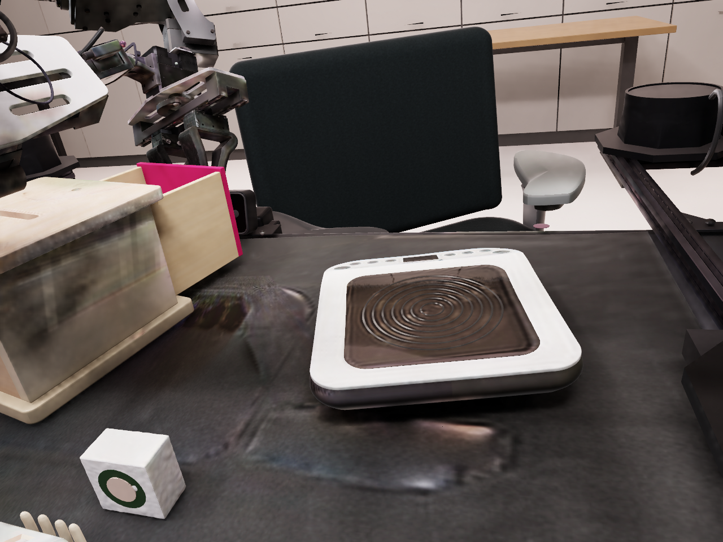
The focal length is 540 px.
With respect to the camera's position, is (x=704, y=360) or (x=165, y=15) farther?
(x=165, y=15)

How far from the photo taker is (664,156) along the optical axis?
0.604m

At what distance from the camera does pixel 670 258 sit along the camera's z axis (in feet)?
1.524

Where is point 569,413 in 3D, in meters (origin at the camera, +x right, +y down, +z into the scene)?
(0.116, 0.079, 0.303)

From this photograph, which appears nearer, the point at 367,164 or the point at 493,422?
the point at 493,422

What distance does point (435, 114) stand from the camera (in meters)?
1.040

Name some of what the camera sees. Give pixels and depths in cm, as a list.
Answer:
- white box (133, 477): 25.7 cm

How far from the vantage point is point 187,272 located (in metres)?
0.465

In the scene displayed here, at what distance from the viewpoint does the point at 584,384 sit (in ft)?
1.059

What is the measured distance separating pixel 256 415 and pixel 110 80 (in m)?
0.353

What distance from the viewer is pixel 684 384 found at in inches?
10.47

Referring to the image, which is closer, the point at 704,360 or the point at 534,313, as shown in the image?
the point at 704,360

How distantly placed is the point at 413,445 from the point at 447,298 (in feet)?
0.350

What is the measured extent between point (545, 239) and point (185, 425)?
1.155 feet

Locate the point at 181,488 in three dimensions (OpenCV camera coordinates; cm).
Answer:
(-9.2, 11.2, 28.0)

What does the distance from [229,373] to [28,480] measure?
0.126 m

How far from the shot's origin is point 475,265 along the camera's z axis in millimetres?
400

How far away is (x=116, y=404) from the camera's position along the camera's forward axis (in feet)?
1.162
